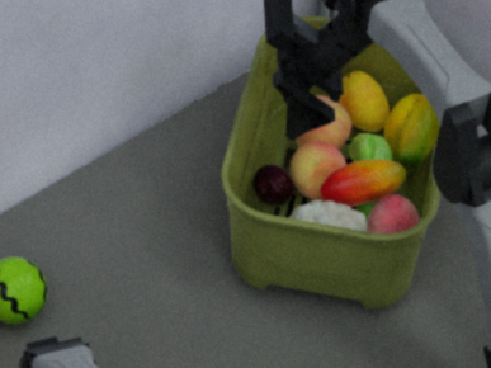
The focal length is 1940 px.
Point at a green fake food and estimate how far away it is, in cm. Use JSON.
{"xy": [15, 292], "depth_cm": 245.3}
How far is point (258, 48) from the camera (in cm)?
263.7
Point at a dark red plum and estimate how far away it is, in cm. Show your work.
Location: (270, 180)
Edge pixels: (257, 170), (289, 201)
Span in pixels = √((289 - 257)² + (201 - 170)²) = 45 px
True span ≈ 6.0 cm
Depth = focal length × true span / span in pixels = 1940 × 6.0 / 45 = 258.7 cm
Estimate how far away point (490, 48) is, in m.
2.637
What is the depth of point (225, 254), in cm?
259.9
